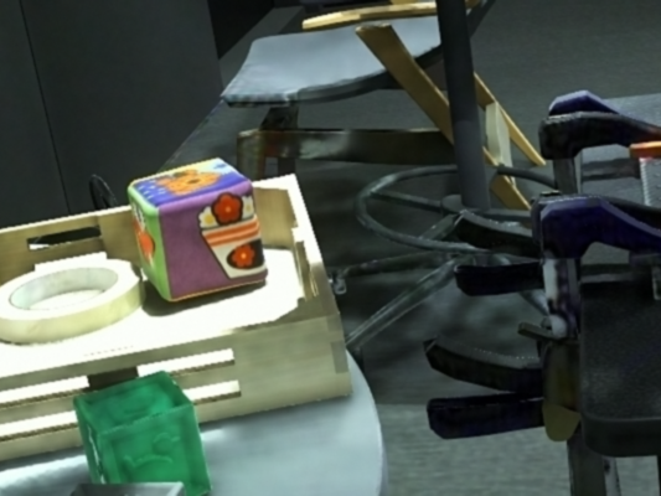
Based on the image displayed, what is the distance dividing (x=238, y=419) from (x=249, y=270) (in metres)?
0.196

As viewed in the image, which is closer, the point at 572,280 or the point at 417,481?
the point at 572,280

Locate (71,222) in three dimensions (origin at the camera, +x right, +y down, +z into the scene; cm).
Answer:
(-19.7, -1.9, 109.3)

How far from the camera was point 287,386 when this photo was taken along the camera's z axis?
2.764ft

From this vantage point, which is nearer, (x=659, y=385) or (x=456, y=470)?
(x=659, y=385)

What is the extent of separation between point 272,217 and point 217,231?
0.100 metres

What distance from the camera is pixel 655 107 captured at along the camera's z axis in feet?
3.959

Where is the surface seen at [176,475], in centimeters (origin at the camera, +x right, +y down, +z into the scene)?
(-8.1, 12.0, 75.8)

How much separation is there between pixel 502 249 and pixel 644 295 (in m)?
0.274

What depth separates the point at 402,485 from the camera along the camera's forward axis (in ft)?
7.286

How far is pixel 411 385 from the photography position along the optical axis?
2.553 meters

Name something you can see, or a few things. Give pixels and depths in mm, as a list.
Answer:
- colourful number cube [180, 239]: 996 mm
- swivel chair [452, 50]: 2530 mm

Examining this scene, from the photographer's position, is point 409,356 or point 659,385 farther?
point 409,356

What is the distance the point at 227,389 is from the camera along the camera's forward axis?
87.1 cm

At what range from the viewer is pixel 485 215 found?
8.627 ft

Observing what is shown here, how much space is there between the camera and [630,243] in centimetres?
85.2

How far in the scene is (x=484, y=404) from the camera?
0.930 metres

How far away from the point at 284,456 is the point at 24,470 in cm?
15.5
